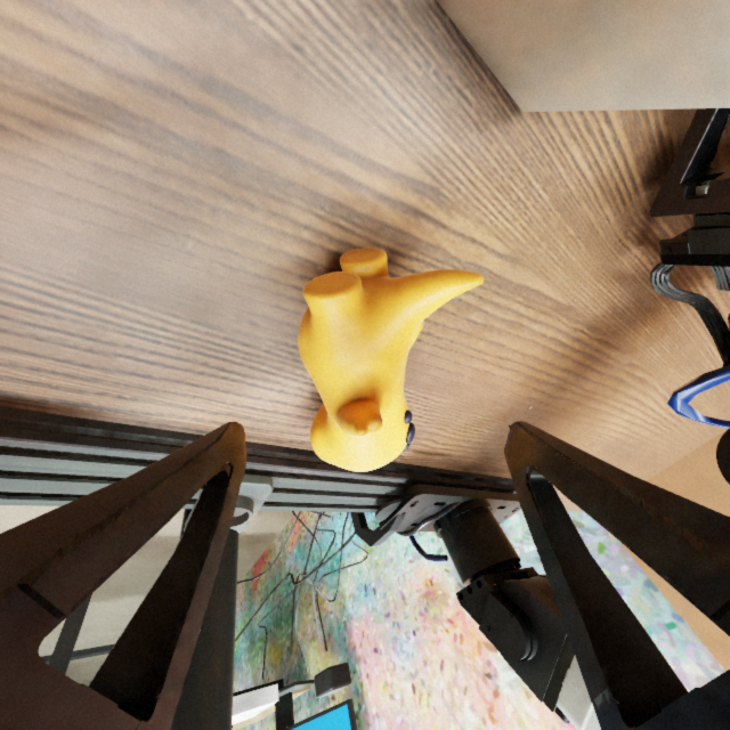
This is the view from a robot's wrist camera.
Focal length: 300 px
Between the spot at (703,160) and the orange dinosaur toy near (364,345), the lens is nearest to the orange dinosaur toy near (364,345).
The extra depth of the spot at (185,337) over the spot at (372,278) is 23 mm.
The distance between the camera and the spot at (375,259) comes out to 140 mm.
